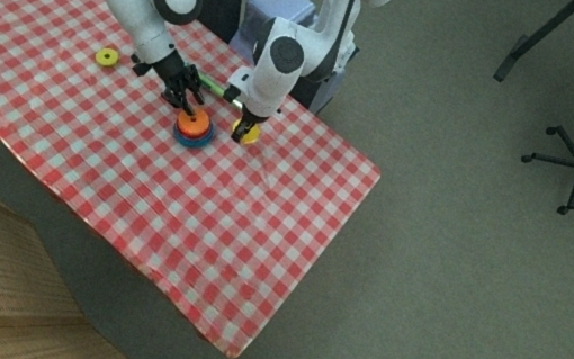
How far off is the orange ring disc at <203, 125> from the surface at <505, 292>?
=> roughly 6.0 feet
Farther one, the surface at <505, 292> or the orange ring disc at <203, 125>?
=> the surface at <505, 292>
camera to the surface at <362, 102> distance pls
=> roughly 6.9 feet
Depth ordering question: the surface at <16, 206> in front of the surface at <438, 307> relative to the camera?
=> yes
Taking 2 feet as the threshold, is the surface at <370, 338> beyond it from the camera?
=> yes
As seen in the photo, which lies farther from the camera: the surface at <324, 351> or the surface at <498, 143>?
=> the surface at <498, 143>
